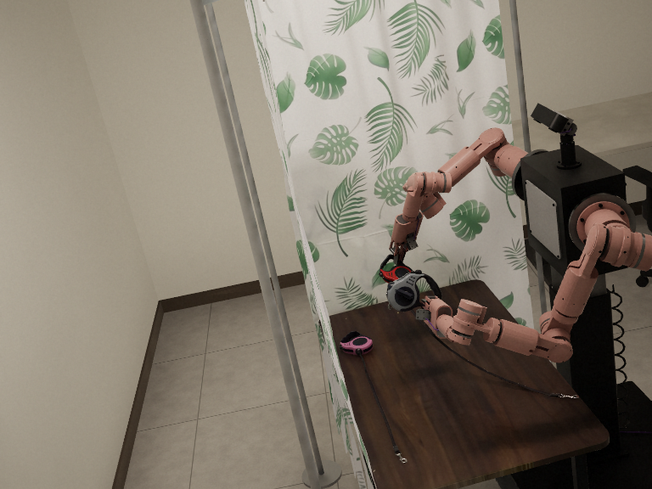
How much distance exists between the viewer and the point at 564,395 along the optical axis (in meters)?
2.278

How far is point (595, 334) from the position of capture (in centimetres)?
248.1

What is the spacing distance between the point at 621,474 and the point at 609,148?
184.2 cm

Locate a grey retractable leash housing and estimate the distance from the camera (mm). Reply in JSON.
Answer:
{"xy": [399, 293], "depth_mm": 2358}

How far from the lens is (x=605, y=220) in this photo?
2053 millimetres

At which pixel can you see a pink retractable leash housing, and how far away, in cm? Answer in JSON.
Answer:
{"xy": [362, 348], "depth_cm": 266.6}

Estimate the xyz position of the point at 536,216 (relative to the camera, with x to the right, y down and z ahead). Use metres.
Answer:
(0.607, -0.080, 2.442)

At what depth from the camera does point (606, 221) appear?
2044 mm

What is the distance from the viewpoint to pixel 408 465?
2.145 m

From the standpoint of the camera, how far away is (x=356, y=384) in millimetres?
2533

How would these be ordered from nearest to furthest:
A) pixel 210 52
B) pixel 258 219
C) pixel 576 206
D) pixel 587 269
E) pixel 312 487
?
pixel 210 52, pixel 312 487, pixel 587 269, pixel 576 206, pixel 258 219

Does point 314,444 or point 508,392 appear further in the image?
point 314,444

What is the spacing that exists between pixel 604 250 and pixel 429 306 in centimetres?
51.0

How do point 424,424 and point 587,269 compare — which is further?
point 424,424

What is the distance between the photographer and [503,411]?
227.4cm

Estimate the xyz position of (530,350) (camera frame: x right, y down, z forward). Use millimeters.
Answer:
(502, 260, 2078)

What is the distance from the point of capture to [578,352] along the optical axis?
2494 mm

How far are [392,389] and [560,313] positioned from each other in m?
0.586

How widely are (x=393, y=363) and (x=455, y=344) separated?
0.206m
